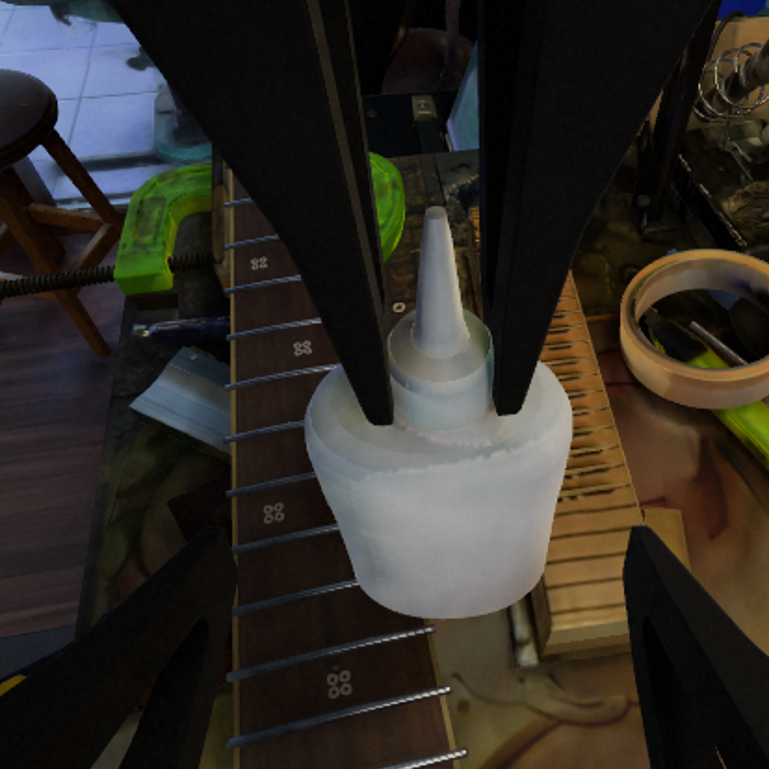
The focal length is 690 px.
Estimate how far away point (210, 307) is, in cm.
40.7
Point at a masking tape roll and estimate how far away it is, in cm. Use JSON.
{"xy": [669, 281], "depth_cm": 39.5}
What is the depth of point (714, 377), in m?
0.334
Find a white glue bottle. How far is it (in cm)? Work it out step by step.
Pixel: (493, 515)
Opposite edges: (323, 492), (560, 488)
Apparent span = √((560 - 323)² + (492 - 488)²) = 237 px
True span ≈ 4.1 cm
Depth = focal length × true span / apparent span = 690 × 4.1 / 237 = 11.9 cm
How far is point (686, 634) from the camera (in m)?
0.093
